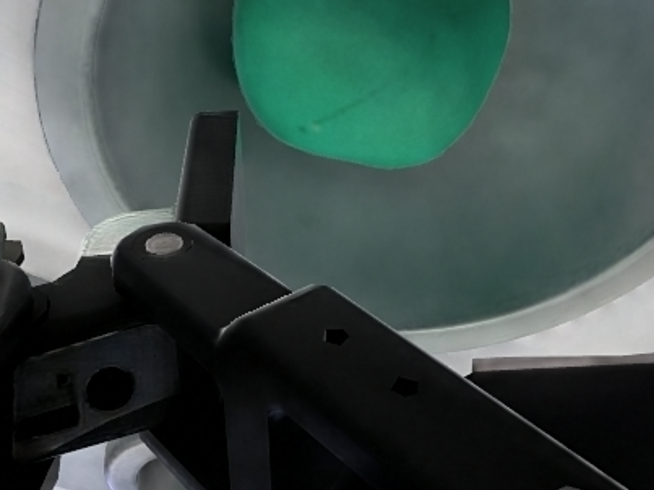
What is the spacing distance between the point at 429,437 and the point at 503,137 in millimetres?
203

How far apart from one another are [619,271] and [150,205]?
11.6cm

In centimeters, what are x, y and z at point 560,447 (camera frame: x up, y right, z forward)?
(-1.6, 1.8, 7.8)

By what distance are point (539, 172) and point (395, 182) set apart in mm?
40

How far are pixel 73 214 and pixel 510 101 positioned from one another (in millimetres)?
122

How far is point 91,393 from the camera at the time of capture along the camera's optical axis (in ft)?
0.362

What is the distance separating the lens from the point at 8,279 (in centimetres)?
10.4

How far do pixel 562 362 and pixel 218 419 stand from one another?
1.74 inches

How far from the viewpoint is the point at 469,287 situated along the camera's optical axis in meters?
0.263

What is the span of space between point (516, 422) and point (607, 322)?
0.195 meters

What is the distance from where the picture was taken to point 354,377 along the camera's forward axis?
8.4 centimetres

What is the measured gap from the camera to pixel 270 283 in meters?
0.104

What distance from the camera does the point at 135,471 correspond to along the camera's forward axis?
25.9 cm

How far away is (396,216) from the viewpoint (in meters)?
0.274

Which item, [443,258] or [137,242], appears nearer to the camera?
[137,242]

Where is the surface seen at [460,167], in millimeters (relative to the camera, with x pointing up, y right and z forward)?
(22, 37, 275)

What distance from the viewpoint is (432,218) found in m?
0.274

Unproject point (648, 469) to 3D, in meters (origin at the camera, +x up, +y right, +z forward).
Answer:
(-0.019, 0.027, 0.084)

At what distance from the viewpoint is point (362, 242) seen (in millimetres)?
270

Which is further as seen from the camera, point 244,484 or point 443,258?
point 443,258
